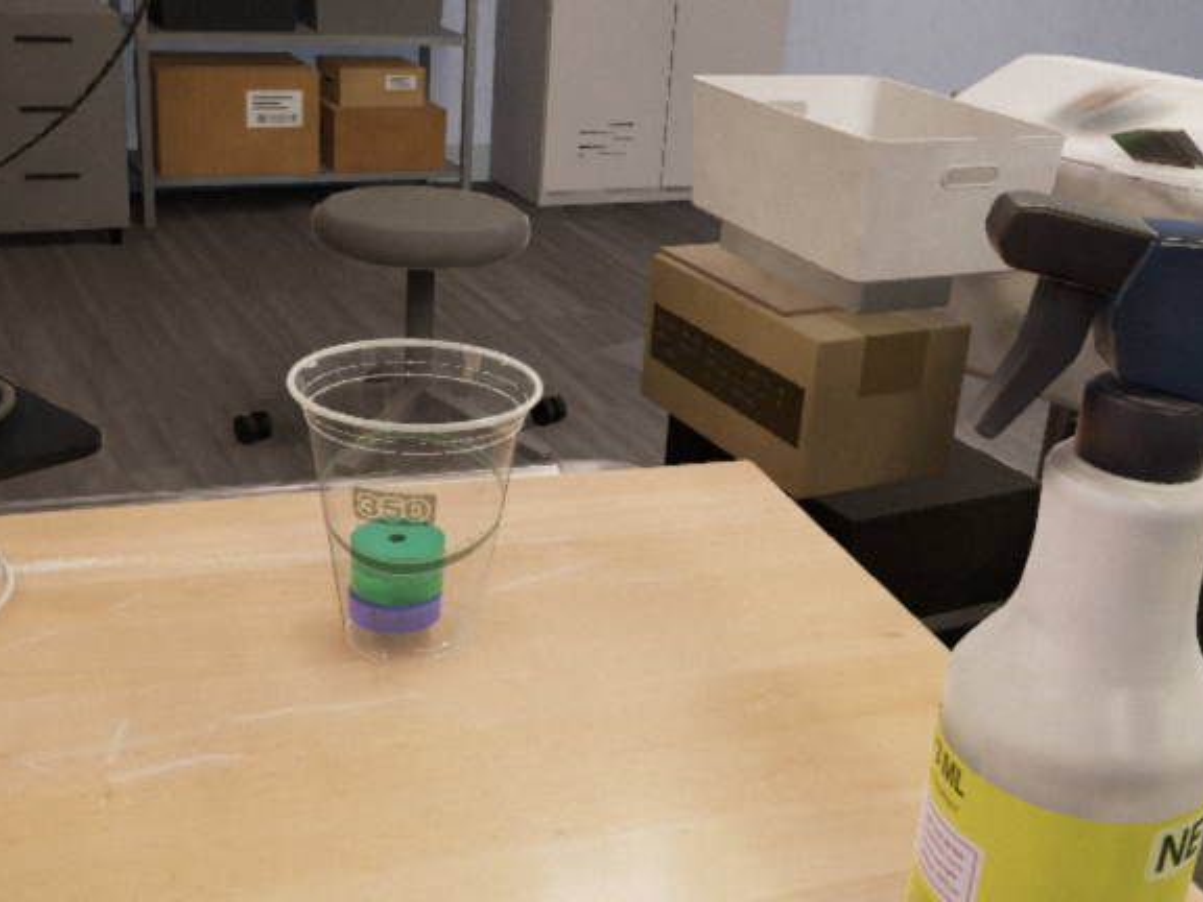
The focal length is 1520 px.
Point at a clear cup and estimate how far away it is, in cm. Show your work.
Position in the image: (393, 539)
Endpoints: (404, 338), (473, 638)
Size in the image = √((473 - 404)² + (638 - 338)²) = 308 px
Actual size ≈ 12.3 cm
Distance = focal length · actual size / size in the image = 1520 · 12.3 / 308 = 60.7 cm
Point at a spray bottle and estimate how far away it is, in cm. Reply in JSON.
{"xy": [1018, 769], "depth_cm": 35.0}
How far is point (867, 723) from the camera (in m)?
0.577
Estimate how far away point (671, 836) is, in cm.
50.3
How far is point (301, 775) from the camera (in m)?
0.516
